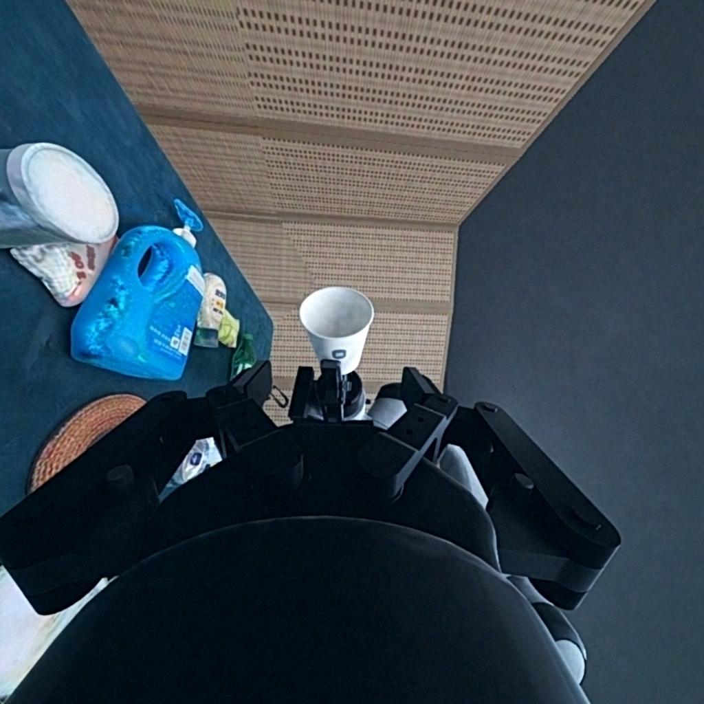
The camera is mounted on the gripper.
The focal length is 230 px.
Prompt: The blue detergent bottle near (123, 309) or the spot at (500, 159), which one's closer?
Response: blue detergent bottle near (123, 309)

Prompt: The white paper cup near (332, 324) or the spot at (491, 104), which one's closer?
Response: white paper cup near (332, 324)

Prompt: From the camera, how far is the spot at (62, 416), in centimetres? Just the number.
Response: 25.8

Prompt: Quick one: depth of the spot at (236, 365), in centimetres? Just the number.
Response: 63.7

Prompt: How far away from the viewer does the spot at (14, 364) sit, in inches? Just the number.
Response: 8.6

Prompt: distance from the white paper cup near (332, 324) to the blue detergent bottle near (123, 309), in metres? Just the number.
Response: 0.243

